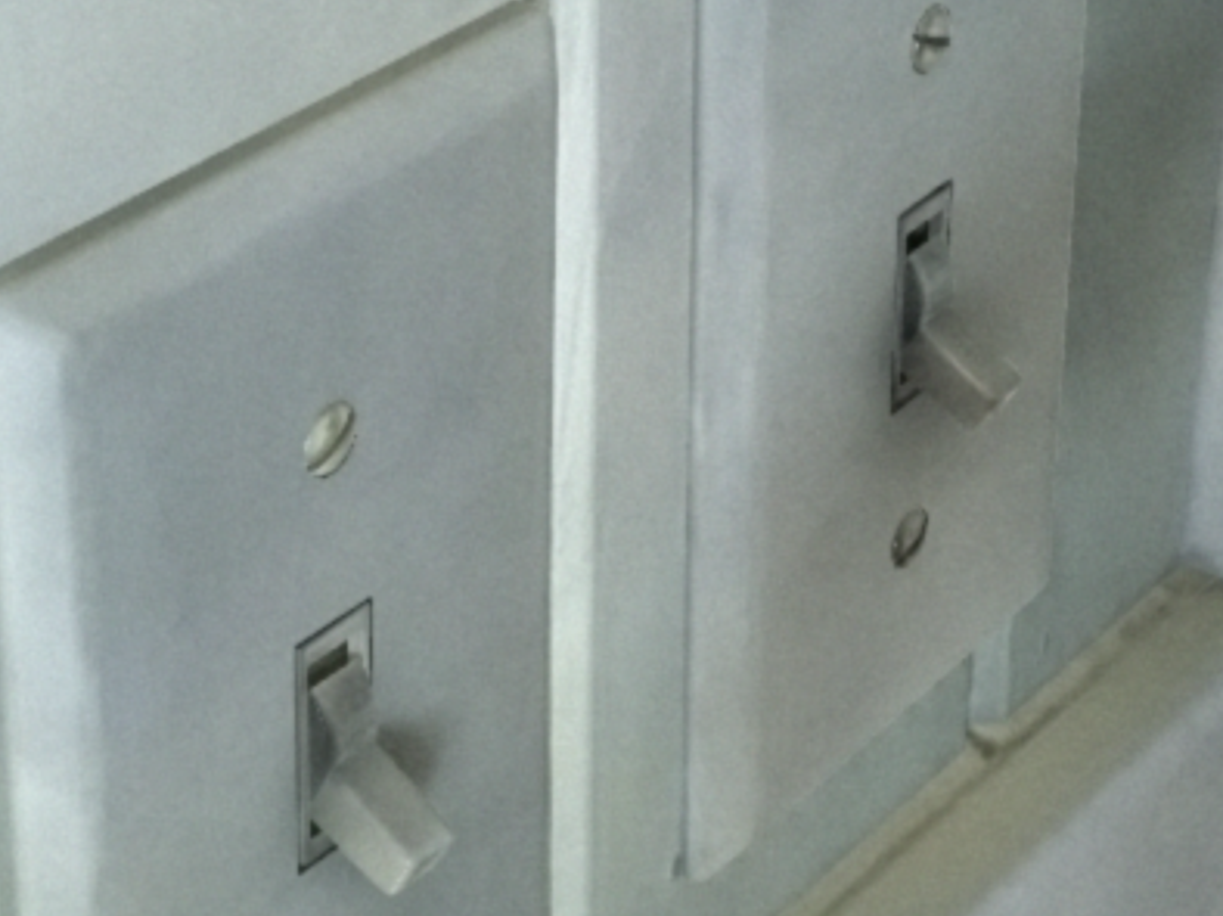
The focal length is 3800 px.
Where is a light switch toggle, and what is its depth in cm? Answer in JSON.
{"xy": [342, 709], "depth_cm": 33.0}
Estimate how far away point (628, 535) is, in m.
0.38
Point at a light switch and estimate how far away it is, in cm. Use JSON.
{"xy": [827, 572], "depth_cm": 40.1}
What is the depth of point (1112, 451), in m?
0.46
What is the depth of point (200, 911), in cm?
32.5
